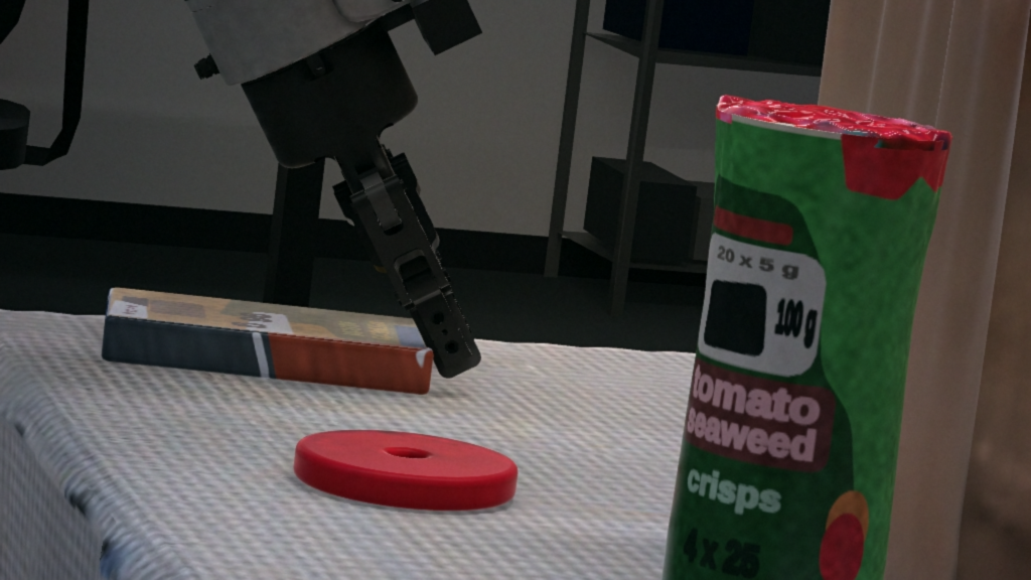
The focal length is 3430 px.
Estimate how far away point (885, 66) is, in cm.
128.4
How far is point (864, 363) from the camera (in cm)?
101.0
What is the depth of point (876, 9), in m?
1.31
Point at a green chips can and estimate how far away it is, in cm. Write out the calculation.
Location: (824, 294)
Endpoints: (697, 337), (907, 362)
Span in pixels = sqrt((907 - 697)^2 + (362 - 337)^2) = 211 px
Actual span ≈ 6.3 cm
Distance = focal length * actual span / span in pixels = 3430 * 6.3 / 211 = 102.4 cm
